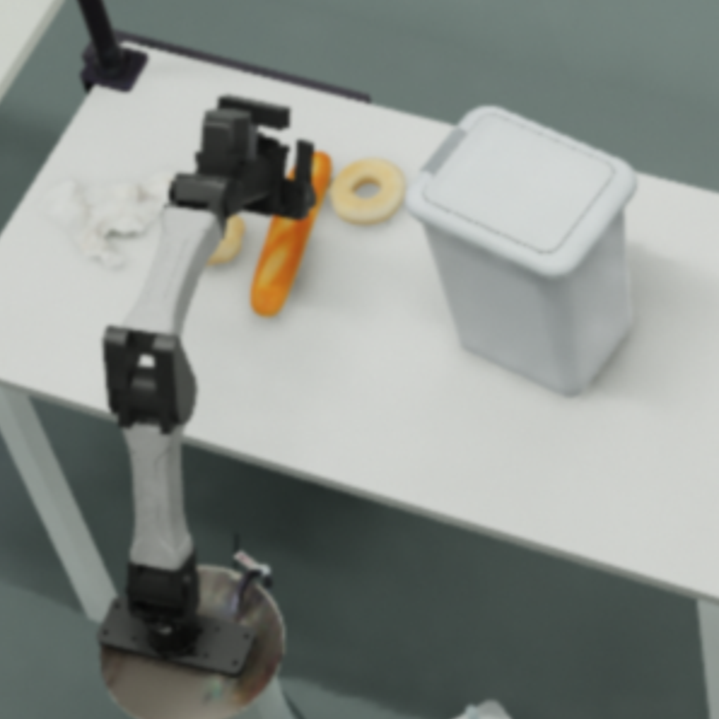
Q1. Find the distance between the white trash can located at (534, 215) and the camera. Use a full sentence.
A1. The photo places the white trash can located at (534, 215) at a depth of 11.2 feet.

Q2. How far off is the tan ring bagel located at (382, 201) from whoever took this picture? Use a full sentence.
A2. In this image, the depth of the tan ring bagel located at (382, 201) is roughly 12.7 feet.

Q3. Could you estimate how far the point at (343, 1) is from the camera? Tell me briefly.
A3. The camera depth at the point at (343, 1) is 16.9 feet.

Q4. Between the point at (343, 372) and the tan ring bagel located at (382, 201), what's the distance? Use a full sentence.
A4. A straight line from the point at (343, 372) to the tan ring bagel located at (382, 201) would be 0.9 feet long.

Q5. Distance of the point at (338, 196) from the lens? Use a full sentence.
A5. In this image, the depth of the point at (338, 196) is roughly 12.7 feet.

Q6. Quick one: depth of the white crumpled scrap located at (97, 218)? Use a full sentence.
A6. The estimated depth of the white crumpled scrap located at (97, 218) from the camera is 12.9 feet.

Q7. Verify: the point at (445, 235) has smaller depth from the camera than the point at (129, 483).
A7. Yes.

